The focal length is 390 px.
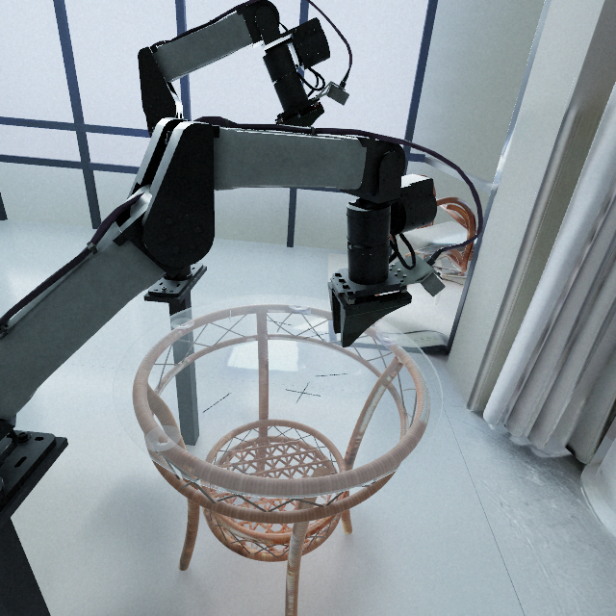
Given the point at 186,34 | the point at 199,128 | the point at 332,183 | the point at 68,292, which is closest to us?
the point at 199,128

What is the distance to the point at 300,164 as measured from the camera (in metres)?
0.400

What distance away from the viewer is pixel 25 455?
445 mm

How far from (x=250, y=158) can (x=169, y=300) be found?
56.2 centimetres

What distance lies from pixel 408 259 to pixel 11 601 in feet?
2.131

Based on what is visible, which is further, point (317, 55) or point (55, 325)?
point (317, 55)

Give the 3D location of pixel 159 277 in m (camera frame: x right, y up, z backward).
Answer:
(-0.142, 0.029, -0.370)

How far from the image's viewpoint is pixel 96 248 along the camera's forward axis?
1.146 ft

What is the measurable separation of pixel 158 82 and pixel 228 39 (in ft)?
0.502

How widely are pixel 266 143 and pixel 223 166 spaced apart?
0.168ft

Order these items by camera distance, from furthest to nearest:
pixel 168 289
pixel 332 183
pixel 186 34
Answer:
1. pixel 168 289
2. pixel 186 34
3. pixel 332 183

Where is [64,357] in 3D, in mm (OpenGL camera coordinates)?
(-227, -46, -360)

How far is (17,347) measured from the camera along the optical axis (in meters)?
0.336

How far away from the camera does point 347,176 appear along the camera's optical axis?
0.430 metres

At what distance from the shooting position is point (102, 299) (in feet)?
1.165

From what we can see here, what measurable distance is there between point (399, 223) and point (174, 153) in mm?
313

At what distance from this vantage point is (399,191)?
0.469 meters

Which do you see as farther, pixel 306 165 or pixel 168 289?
pixel 168 289

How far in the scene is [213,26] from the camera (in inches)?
28.00

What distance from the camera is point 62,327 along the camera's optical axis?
1.139ft

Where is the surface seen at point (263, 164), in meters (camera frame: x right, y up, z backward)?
(-0.044, 0.141, -0.378)

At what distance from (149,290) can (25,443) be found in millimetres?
445

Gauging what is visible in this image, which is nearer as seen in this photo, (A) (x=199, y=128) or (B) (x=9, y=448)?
(A) (x=199, y=128)
